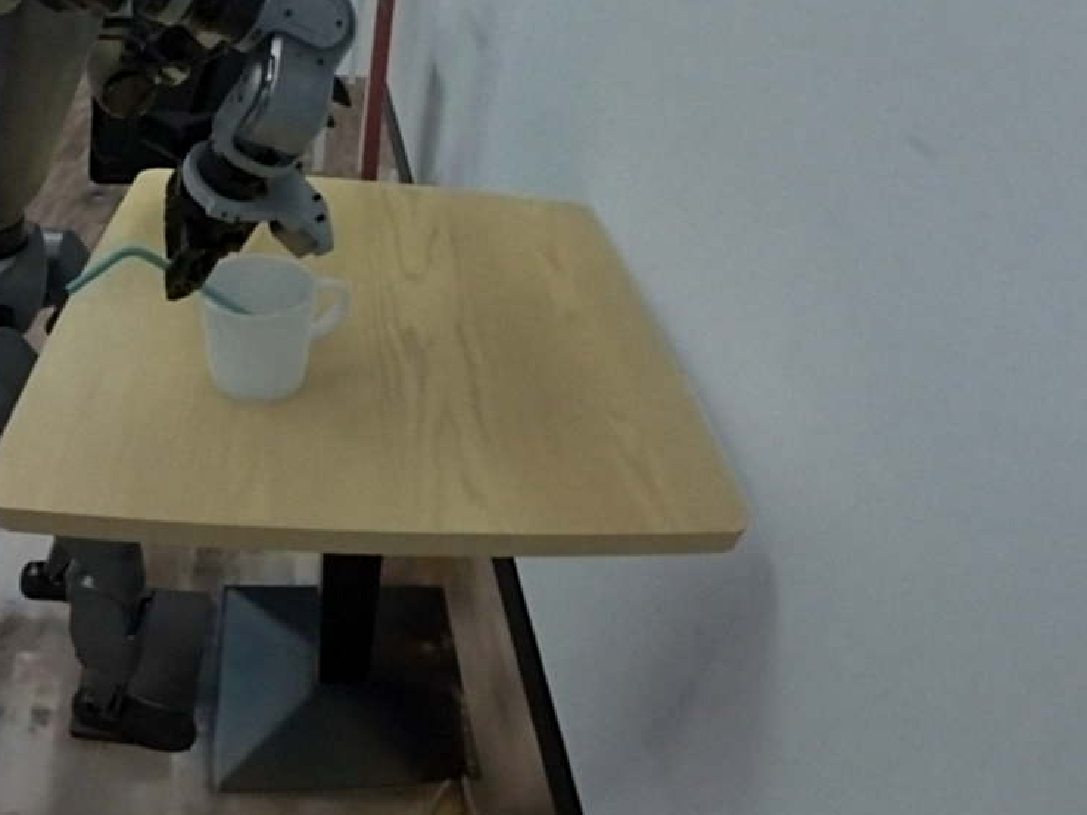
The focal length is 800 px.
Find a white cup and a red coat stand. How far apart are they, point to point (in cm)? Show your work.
White cup: at (280, 347), depth ~ 60.8 cm
Red coat stand: at (382, 43), depth ~ 167.5 cm
Offset in the image plane ~ 72.3 cm
Depth offset = 167.5 - 60.8 = 106.7 cm
Total distance = sqrt(offset in the image plane**2 + depth offset**2) = sqrt(72.3**2 + 106.7**2) = 128.9 cm
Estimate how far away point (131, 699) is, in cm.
104.9
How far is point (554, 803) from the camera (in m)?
1.088
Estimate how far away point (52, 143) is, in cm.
68.5
